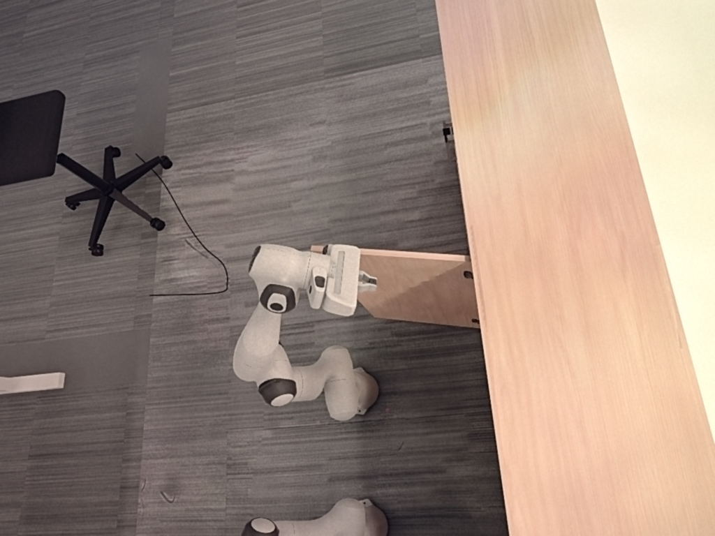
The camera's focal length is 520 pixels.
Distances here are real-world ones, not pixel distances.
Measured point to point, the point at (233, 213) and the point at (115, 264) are 0.67 metres apart.
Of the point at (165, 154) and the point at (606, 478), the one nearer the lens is the point at (606, 478).
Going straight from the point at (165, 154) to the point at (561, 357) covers 2.32 metres.
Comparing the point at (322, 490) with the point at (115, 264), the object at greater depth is the point at (115, 264).
